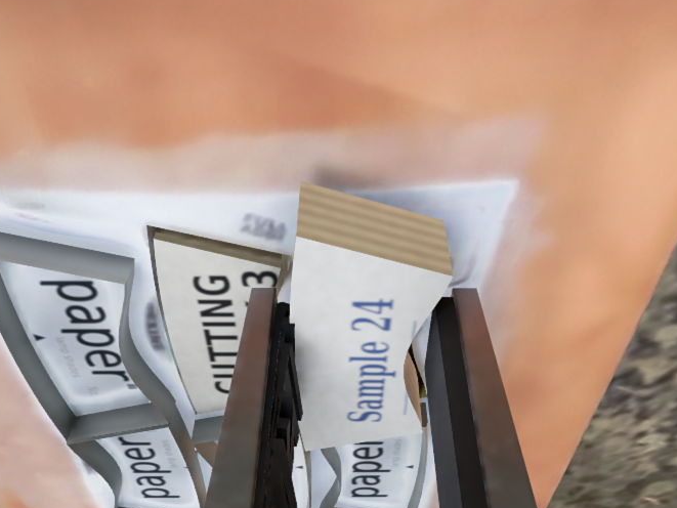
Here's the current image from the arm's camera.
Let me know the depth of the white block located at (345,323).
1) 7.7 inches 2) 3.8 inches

2

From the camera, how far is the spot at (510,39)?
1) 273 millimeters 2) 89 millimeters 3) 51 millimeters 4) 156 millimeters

2

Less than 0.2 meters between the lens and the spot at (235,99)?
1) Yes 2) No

1

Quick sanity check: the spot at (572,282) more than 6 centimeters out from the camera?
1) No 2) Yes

2

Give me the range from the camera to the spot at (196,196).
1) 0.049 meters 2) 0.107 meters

2

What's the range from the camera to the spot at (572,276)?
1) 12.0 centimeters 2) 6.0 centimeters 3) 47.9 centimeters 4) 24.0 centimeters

1

